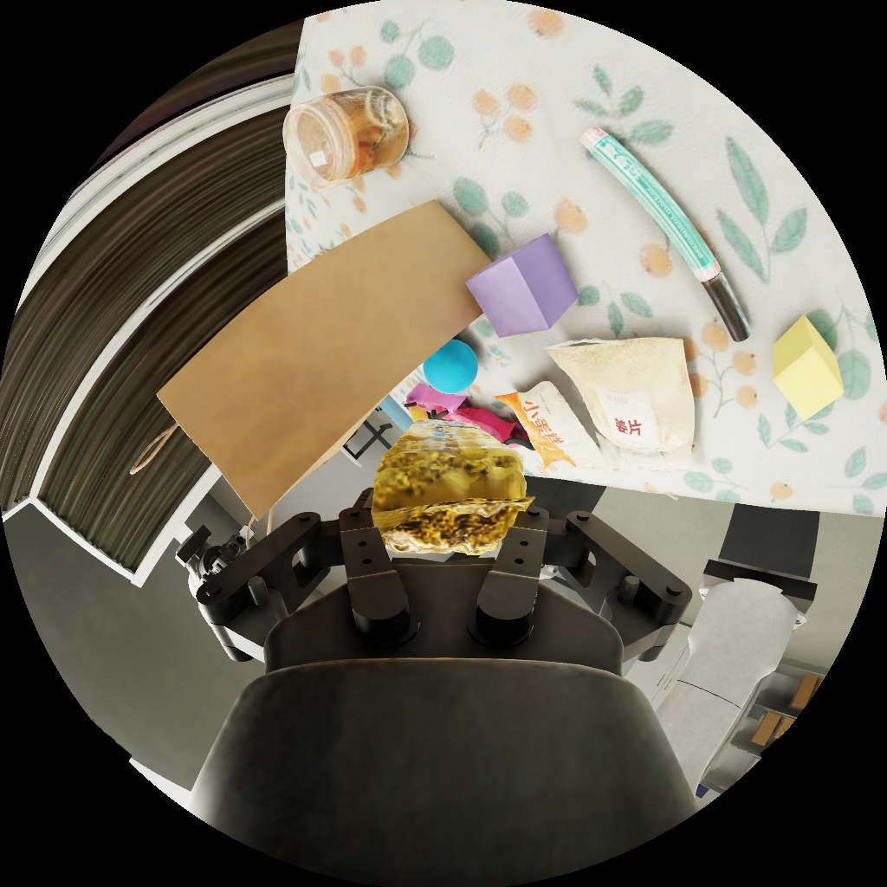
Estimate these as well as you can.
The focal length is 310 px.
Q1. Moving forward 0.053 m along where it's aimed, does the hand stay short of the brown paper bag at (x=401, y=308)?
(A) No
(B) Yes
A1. (B)

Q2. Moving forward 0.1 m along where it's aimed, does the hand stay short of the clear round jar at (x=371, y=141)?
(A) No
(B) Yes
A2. (A)

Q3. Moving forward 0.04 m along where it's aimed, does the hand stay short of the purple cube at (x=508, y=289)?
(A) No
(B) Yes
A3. (B)

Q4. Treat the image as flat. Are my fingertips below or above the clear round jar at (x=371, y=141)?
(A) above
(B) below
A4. (B)

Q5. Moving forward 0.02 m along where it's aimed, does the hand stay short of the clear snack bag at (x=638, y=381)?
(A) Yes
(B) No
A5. (A)

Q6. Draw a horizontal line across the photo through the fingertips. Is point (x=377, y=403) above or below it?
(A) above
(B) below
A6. (A)

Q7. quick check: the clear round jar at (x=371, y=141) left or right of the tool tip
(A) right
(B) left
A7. (B)

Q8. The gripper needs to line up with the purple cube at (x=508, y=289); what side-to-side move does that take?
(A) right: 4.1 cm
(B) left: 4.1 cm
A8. (A)

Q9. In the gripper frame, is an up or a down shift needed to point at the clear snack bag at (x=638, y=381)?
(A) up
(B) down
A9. (A)

